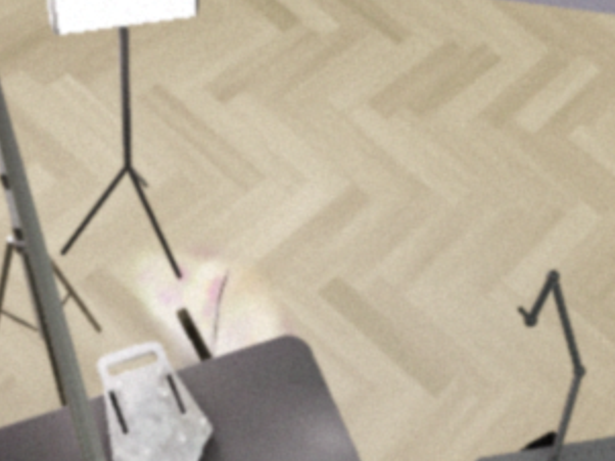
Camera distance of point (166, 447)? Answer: 1.77 m
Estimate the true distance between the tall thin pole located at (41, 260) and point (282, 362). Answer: 0.86 m
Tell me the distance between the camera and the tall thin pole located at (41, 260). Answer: 1.13 m
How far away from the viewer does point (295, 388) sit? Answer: 1.89 m
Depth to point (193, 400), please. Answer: 1.83 m
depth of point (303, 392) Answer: 1.89 m
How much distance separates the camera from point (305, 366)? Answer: 1.92 m
